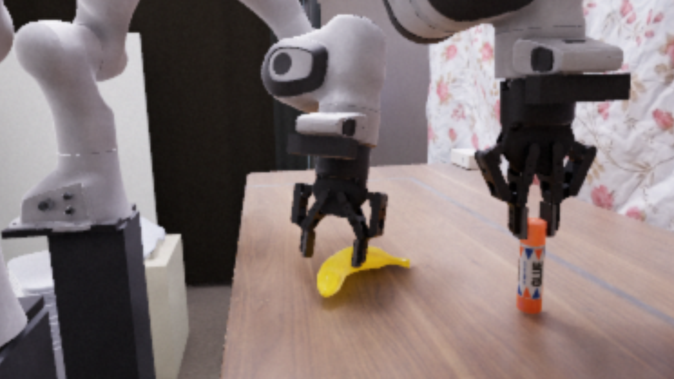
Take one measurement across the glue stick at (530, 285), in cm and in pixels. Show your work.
Actual span ≈ 7.8 cm
Edges: (529, 313), (532, 246)
Span in pixels = √((532 - 529)² + (313 - 246)²) = 67 px
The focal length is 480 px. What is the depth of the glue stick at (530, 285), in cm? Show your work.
Distance from the camera = focal length · actual span / span in pixels = 480 · 7.8 / 67 = 55.9 cm
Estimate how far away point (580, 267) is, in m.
0.684
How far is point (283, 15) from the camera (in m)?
0.808
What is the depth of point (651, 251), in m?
0.740
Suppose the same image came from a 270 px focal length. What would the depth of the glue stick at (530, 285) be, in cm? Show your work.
Distance from the camera = focal length · actual span / span in pixels = 270 · 7.8 / 67 = 31.4 cm
